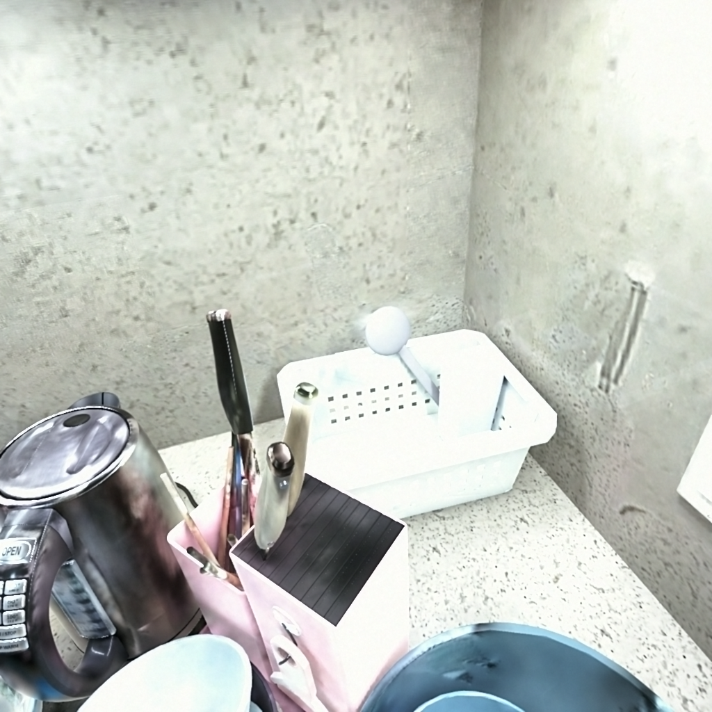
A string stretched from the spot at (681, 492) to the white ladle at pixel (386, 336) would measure 380 mm.
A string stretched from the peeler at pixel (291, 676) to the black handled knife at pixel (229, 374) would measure 247 mm.
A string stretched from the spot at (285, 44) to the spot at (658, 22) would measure 352 mm.
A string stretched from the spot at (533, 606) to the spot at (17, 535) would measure 492 mm.
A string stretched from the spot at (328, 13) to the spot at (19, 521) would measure 564 mm.
